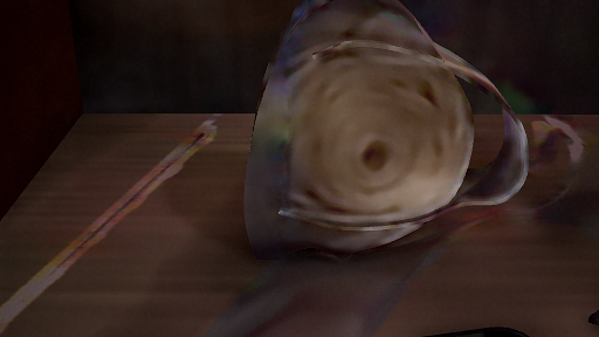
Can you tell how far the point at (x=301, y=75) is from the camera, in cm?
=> Its depth is about 26.2 cm.
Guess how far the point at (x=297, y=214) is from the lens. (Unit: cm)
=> Roughly 28.5 cm from the viewpoint.
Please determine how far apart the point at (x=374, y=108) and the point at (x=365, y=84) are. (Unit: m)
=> It comes to 0.010 m.
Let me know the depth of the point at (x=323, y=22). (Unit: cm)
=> That's 25.3 cm.
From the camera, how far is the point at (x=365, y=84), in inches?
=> The camera is 10.4 in from the point at (x=365, y=84).
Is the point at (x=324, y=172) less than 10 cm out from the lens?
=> Nope.
